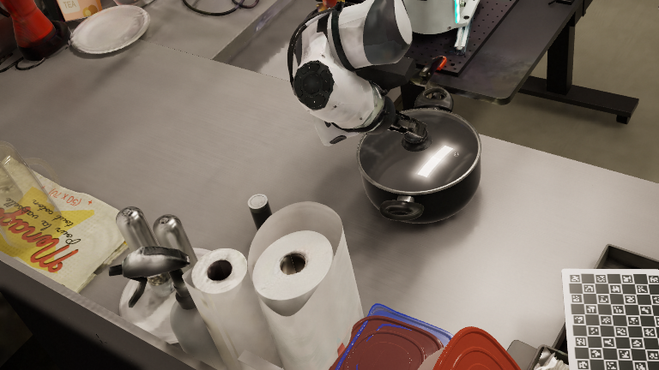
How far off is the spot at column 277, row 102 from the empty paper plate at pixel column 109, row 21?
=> 73 centimetres
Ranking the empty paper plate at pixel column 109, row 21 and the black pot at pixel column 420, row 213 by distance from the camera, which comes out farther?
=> the empty paper plate
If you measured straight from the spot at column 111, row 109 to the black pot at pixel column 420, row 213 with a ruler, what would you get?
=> 96 centimetres
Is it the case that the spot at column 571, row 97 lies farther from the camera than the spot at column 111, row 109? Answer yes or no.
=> yes
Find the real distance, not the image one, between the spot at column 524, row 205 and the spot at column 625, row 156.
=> 148 centimetres
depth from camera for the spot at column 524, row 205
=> 152 centimetres
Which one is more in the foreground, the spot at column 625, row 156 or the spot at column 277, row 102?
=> the spot at column 277, row 102
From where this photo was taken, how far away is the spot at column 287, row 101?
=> 188 centimetres
